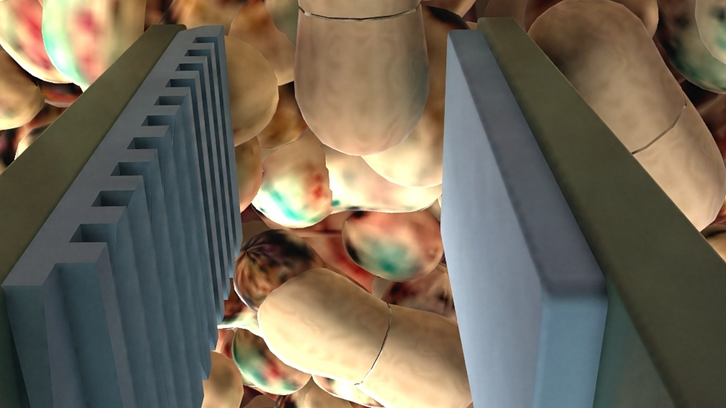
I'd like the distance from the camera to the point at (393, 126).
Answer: About 8.0 centimeters.
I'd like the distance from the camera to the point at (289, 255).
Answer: About 10.2 centimeters.
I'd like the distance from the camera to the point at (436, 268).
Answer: About 11.3 centimeters.
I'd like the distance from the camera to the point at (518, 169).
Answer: About 5.0 centimeters.
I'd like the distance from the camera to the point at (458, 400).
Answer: About 10.3 centimeters.
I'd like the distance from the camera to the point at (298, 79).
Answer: About 8.1 centimeters.
